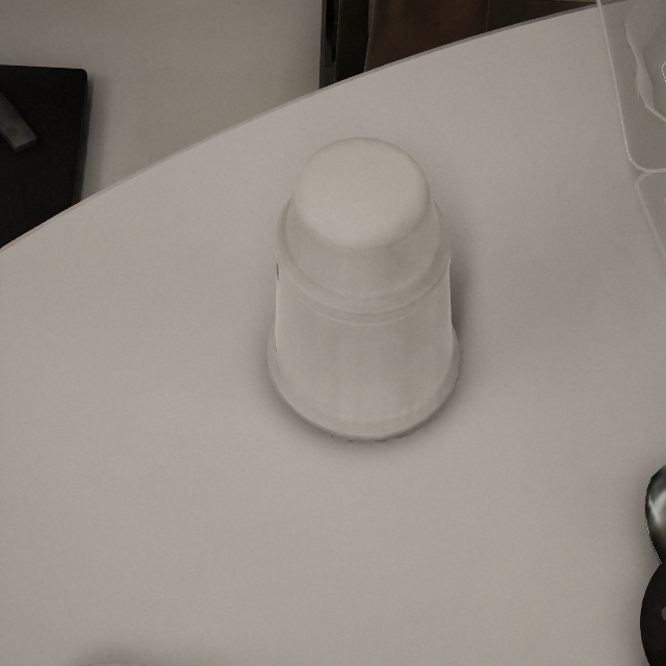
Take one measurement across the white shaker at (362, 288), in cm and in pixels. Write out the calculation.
True size ≈ 3.8 cm
Edges: (276, 288), (449, 288)
Size in pixels = 449 − 276 = 173 px
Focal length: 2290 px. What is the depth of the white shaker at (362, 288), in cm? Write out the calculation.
Distance = focal length × true size ÷ size in pixels = 2290 × 3.8 ÷ 173 = 50.3 cm
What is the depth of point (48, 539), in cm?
52.4
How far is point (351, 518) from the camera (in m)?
0.53
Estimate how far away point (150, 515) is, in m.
0.53
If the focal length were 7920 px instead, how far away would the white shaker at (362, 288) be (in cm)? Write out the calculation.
Distance = focal length × true size ÷ size in pixels = 7920 × 3.8 ÷ 173 = 174.0 cm
